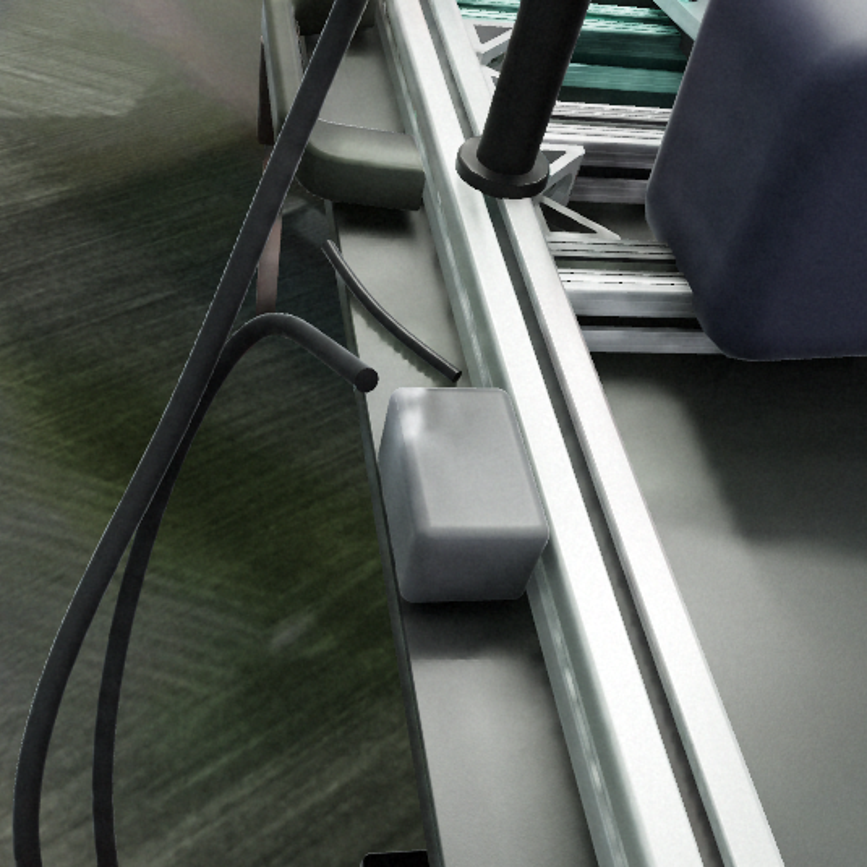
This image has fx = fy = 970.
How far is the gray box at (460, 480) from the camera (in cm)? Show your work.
Real size ≈ 7.7 cm
Opposite edges: (445, 387), (481, 600)
Size in pixels = √((481 - 445)² + (600 - 387)²) = 216 px
Depth = focal length · real size / size in pixels = 970 · 7.7 / 216 = 34.6 cm
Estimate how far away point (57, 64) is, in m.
1.999
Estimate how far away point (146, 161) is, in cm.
182.8
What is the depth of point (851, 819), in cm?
30.6
